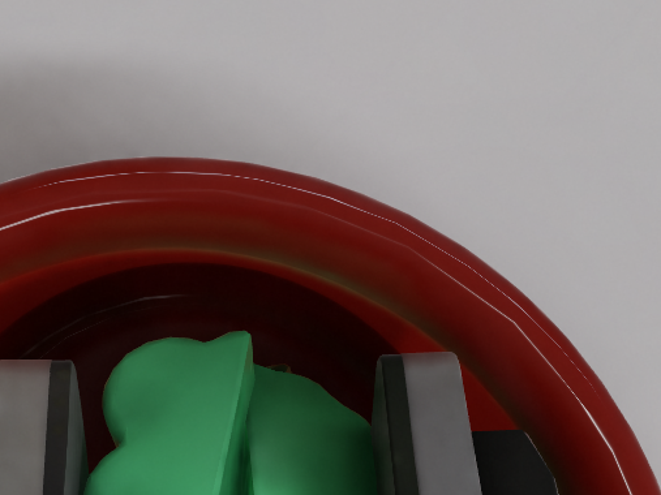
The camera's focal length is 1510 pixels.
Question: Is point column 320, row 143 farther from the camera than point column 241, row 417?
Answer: Yes.

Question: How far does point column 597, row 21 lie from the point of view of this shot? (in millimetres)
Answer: Approx. 215 mm.

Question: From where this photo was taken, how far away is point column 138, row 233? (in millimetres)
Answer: Approx. 131 mm.

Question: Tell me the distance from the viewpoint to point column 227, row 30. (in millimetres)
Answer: Approx. 212 mm.

